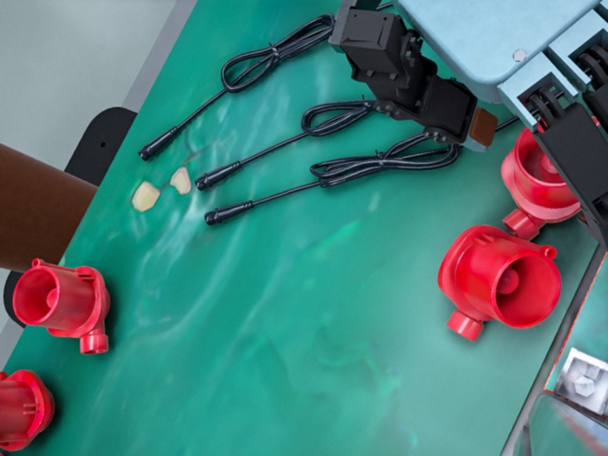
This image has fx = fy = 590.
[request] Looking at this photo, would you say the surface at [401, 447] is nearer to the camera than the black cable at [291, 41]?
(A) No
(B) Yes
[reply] B
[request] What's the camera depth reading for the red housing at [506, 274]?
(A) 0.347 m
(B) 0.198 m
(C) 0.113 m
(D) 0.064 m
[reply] A
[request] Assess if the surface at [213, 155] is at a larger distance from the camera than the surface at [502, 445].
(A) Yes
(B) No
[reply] A
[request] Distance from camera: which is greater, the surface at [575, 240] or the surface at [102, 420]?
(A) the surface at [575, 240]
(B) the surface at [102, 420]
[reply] B
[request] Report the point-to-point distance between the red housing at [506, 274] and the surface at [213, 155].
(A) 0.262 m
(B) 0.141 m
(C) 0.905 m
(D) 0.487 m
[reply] A
